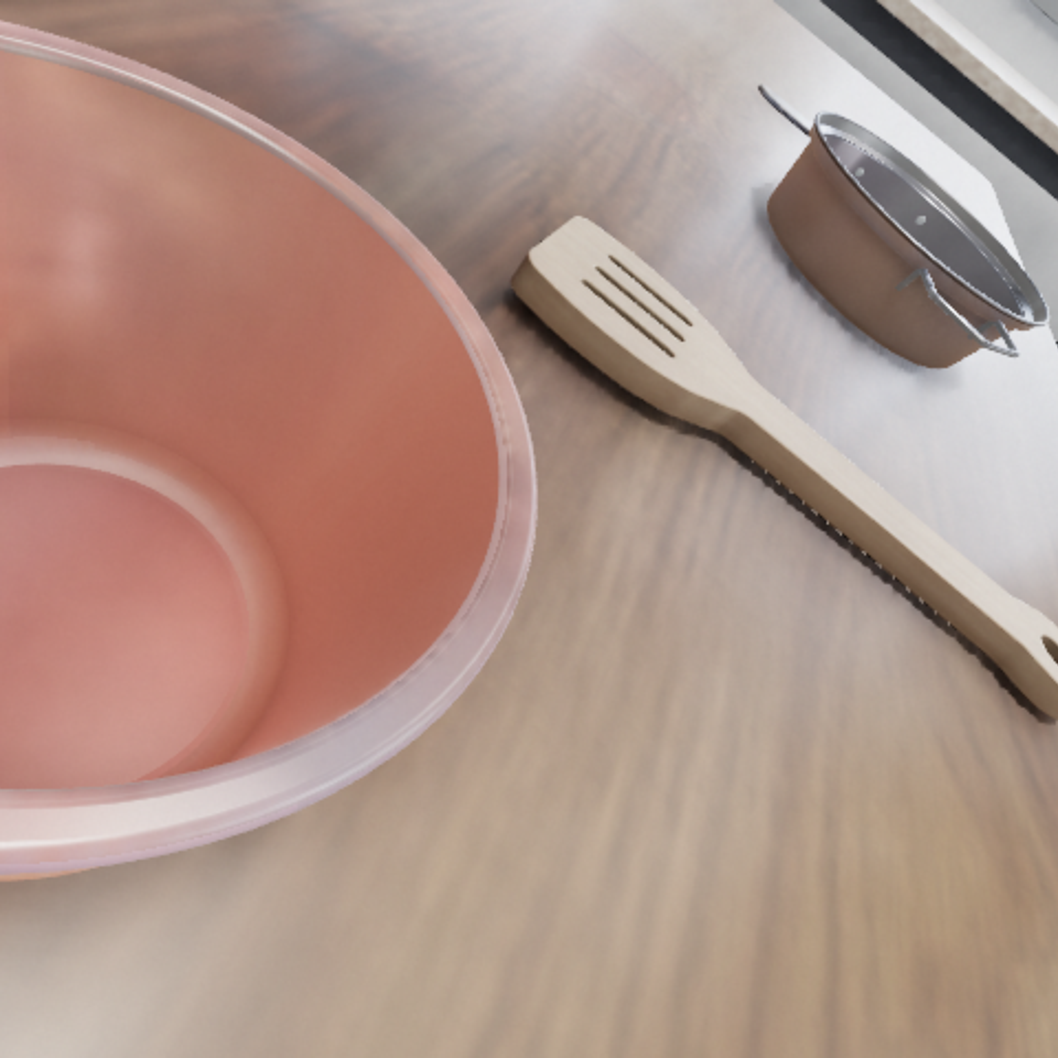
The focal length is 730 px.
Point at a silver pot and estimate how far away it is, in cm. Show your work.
Position in the image: (858, 247)
Endpoints: (793, 164), (1014, 356)
Size in pixels = sqrt((1014 - 793)^2 + (356 - 164)^2) = 293 px
Real size: about 9.0 cm
Depth = focal length * real size / size in pixels = 730 * 9.0 / 293 = 22.4 cm
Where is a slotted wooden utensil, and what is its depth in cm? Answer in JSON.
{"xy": [627, 336], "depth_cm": 14.1}
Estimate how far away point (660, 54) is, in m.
0.310
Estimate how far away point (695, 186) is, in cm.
23.9
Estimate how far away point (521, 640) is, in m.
0.102
